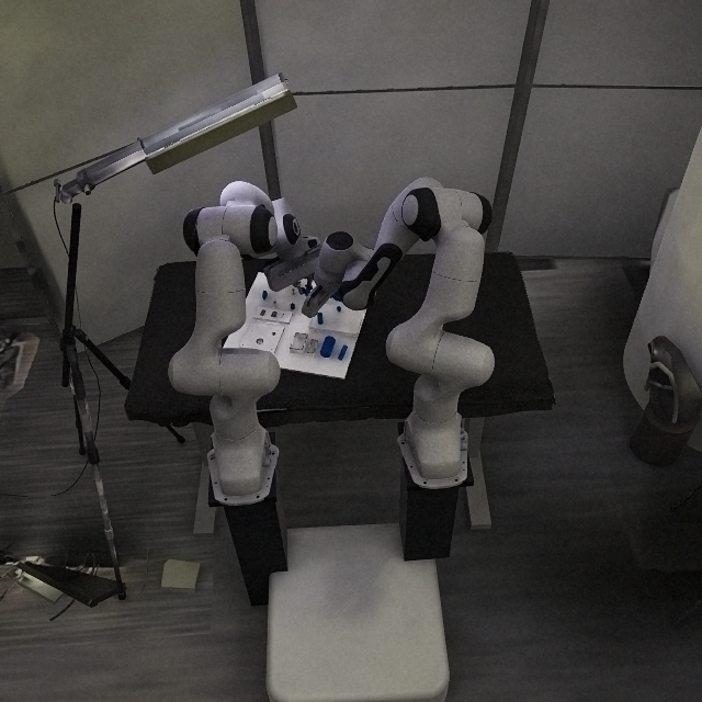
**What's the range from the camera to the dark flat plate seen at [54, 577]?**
8.5 ft

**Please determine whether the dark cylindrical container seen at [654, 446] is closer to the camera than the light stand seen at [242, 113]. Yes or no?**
No

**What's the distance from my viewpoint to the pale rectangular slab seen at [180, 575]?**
8.5 ft

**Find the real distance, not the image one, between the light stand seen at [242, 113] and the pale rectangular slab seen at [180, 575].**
5.2 ft

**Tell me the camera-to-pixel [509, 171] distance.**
10.6 ft

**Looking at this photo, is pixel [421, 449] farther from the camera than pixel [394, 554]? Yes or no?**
No

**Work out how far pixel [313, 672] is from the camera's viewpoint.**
7.2 ft

